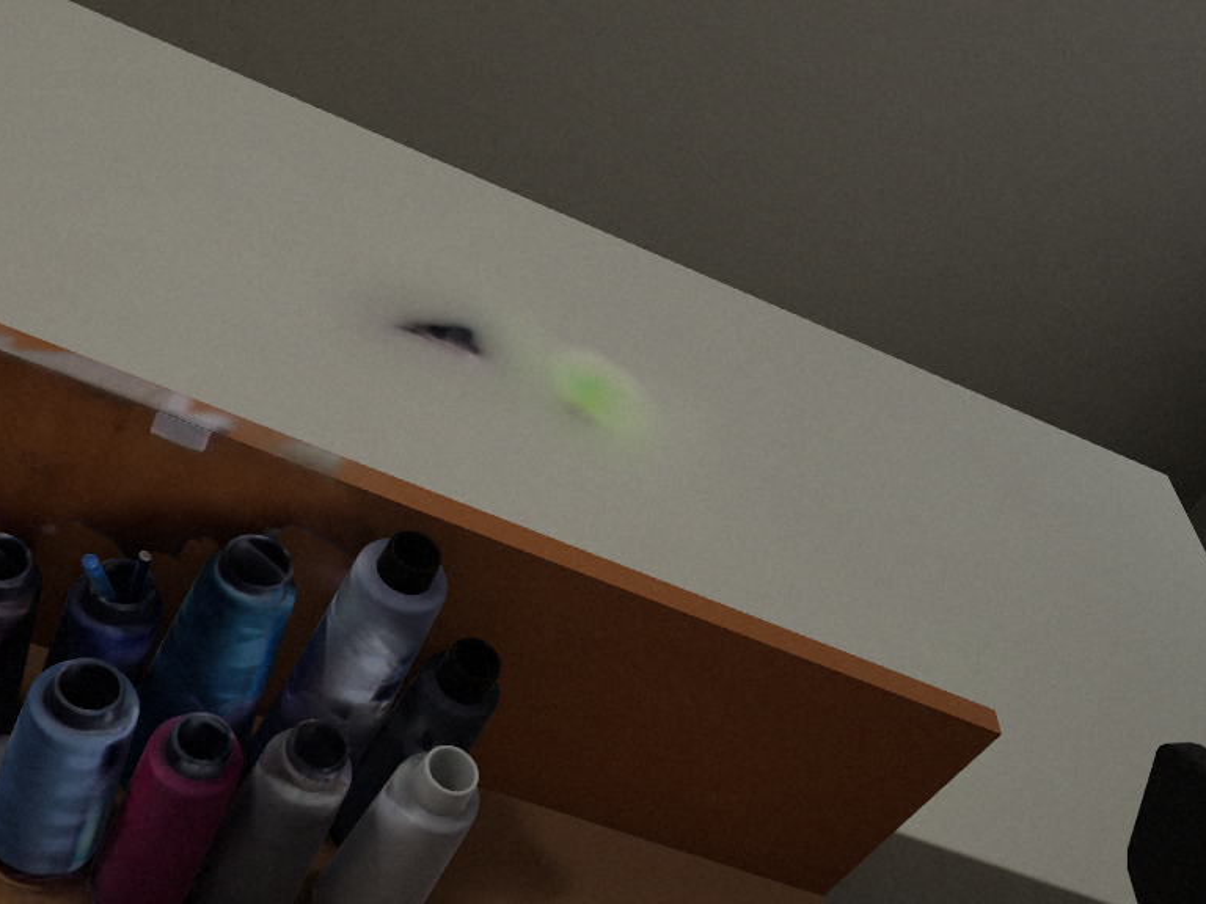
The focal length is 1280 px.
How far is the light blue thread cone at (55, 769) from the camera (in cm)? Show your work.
True span: about 5.3 cm
Endpoints: (4, 753), (117, 790)
Span in the image = sqrt((117 - 4)^2 + (790 - 753)^2) = 119 px
Distance from the camera = focal length * true span / span in the image = 1280 * 5.3 / 119 = 57.0 cm
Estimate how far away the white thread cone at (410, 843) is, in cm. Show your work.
True span: about 4.7 cm
Endpoints: (365, 811), (444, 867)
Span in the image = sqrt((444 - 365)^2 + (867 - 811)^2) = 97 px
Distance from the camera = focal length * true span / span in the image = 1280 * 4.7 / 97 = 62.0 cm
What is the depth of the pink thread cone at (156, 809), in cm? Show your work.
True span: about 4.4 cm
Endpoints: (124, 795), (213, 834)
Span in the image = sqrt((213 - 124)^2 + (834 - 795)^2) = 97 px
Distance from the camera = focal length * true span / span in the image = 1280 * 4.4 / 97 = 58.1 cm
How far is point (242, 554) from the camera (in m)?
0.611
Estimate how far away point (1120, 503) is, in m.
1.283
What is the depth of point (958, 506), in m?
1.143
